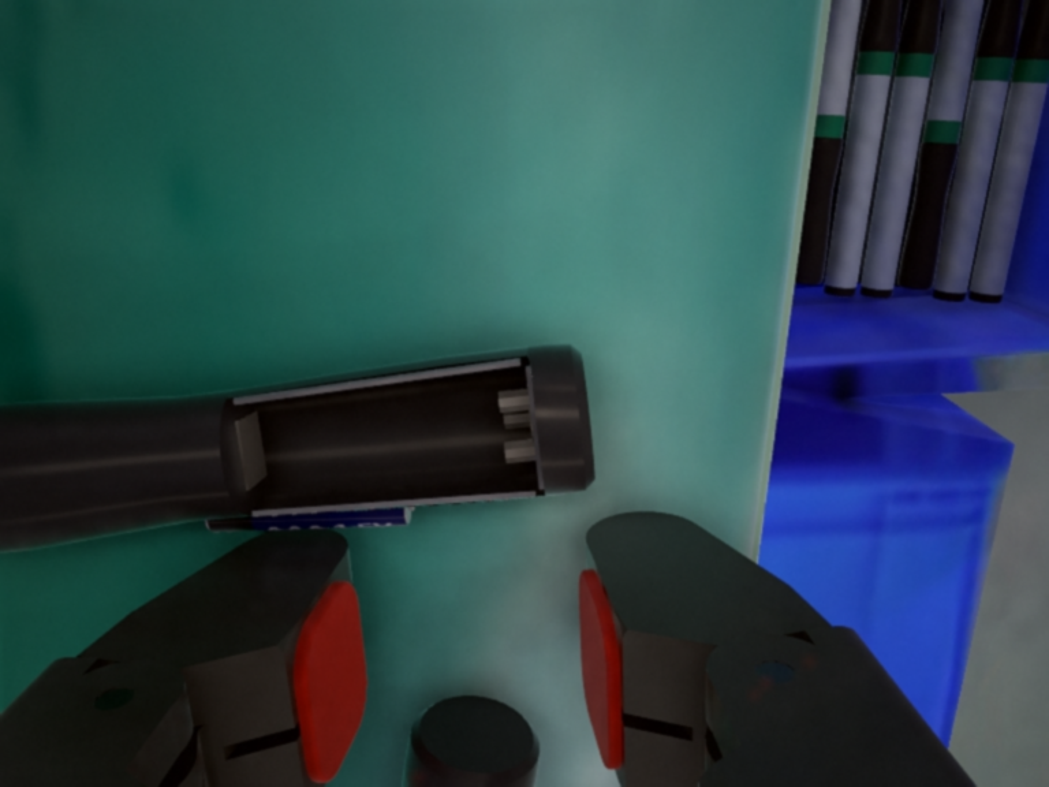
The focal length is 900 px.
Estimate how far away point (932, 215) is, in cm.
77.4
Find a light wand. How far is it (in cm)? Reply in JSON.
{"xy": [235, 455], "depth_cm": 17.7}
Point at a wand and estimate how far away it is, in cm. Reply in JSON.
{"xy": [944, 103], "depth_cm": 74.9}
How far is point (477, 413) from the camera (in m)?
0.193
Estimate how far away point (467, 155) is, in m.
0.180
